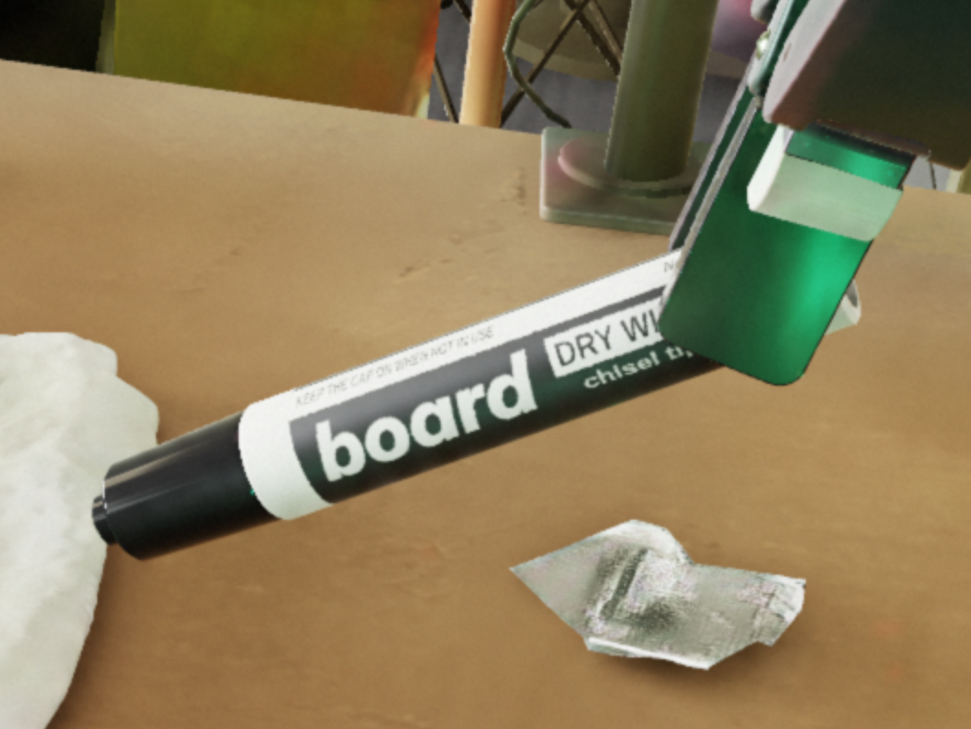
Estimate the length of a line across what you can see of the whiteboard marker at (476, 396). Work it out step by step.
Actual size ≈ 1.8 cm
Endpoints: (453, 330), (495, 447)
Apparent size = √((495 − 453)² + (447 − 330)²) = 124 px
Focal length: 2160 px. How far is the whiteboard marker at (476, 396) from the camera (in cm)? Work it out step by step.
Depth = focal length × actual size ÷ apparent size = 2160 × 1.8 ÷ 124 = 31.4 cm
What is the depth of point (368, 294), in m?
0.711
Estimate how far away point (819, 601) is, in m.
0.582
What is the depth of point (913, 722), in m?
0.539
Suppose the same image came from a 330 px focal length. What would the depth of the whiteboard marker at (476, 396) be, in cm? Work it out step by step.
Depth = focal length × actual size ÷ apparent size = 330 × 1.8 ÷ 124 = 4.8 cm
